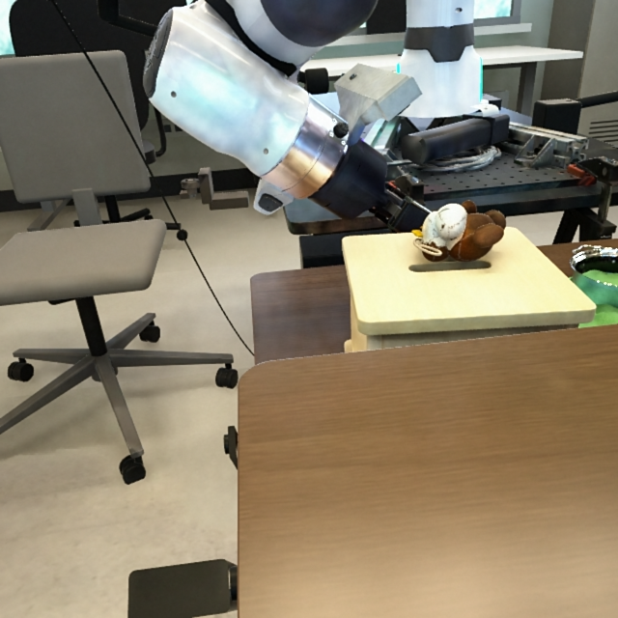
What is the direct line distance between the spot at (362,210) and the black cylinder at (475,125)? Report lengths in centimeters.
42.7
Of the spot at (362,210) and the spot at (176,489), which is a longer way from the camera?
spot at (176,489)
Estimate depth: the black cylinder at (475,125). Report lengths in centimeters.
85.9
